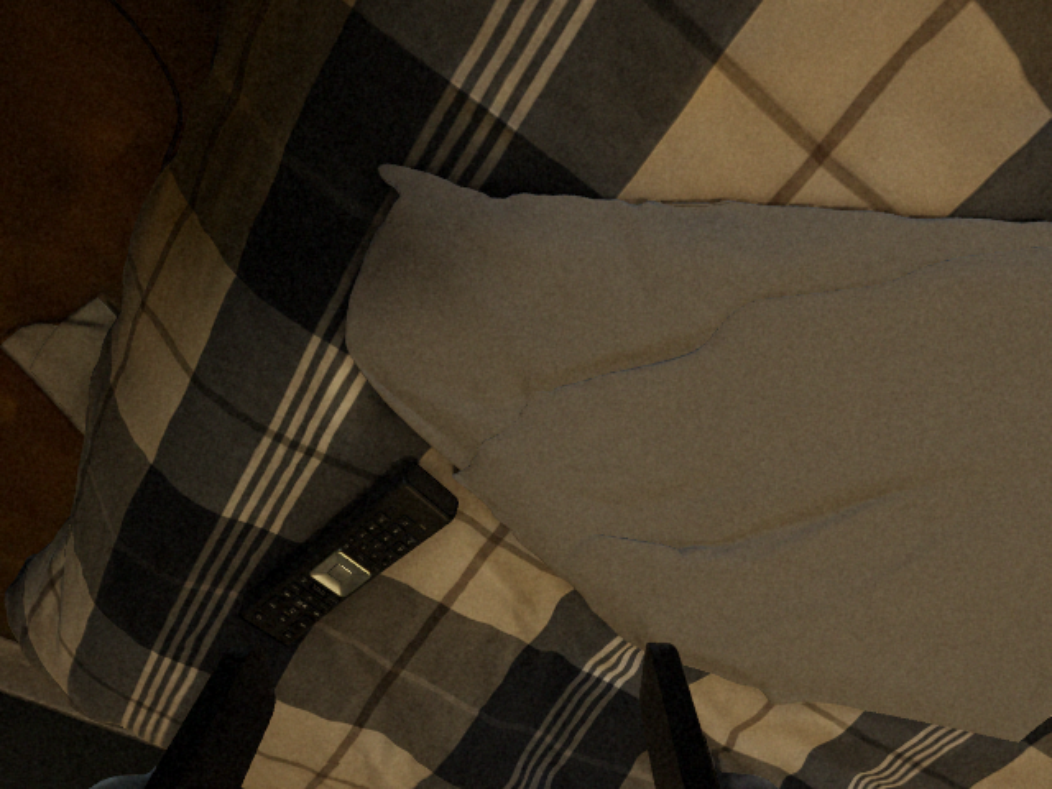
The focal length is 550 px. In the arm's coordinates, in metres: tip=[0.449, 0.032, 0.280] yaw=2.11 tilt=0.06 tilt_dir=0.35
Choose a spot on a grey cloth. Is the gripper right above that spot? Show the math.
Grey cloth: pixel (775, 531)
Where the gripper would land: (501, 333)
Gap right in the image ≈ 0.188 m
Gap up in the image ≈ -0.149 m
Image right, in the arm's axes = (cos(yaw), sin(yaw)) = (cos(2.11), sin(2.11)) = (-0.513, 0.858)
Image up, in the arm's axes = (-sin(yaw), cos(yaw)) = (-0.858, -0.513)
Move = gap right * image right + gap up * image up = 0.188 * (-0.513, 0.858) + (-0.149) * (-0.858, -0.513) = (0.031, 0.238) m
New position = tip + move = (0.449, 0.032) + (0.031, 0.238) = (0.480, 0.270) m
Length of the move = sqrt(0.031^2 + 0.238^2) = 0.240 m
Lined up (within 0.02 m)? 0.240 >= 0.02, so no
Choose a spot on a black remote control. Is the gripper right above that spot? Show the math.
Black remote control: pixel (347, 553)
Where the gripper would land: (501, 333)
Gap right in the image ≈ -0.109 m
Gap up in the image ≈ -0.157 m
Image right, in the arm's axes = (cos(yaw), sin(yaw)) = (cos(2.11), sin(2.11)) = (-0.513, 0.858)
Image up, in the arm's axes = (-sin(yaw), cos(yaw)) = (-0.858, -0.513)
Move = gap right * image right + gap up * image up = -0.109 * (-0.513, 0.858) + (-0.157) * (-0.858, -0.513) = (0.191, -0.013) m
New position = tip + move = (0.449, 0.032) + (0.191, -0.013) = (0.640, 0.019) m
Length of the move = sqrt(0.191^2 + (-0.013)^2) = 0.191 m
Lined up (within 0.02 m)? 0.191 >= 0.02, so no
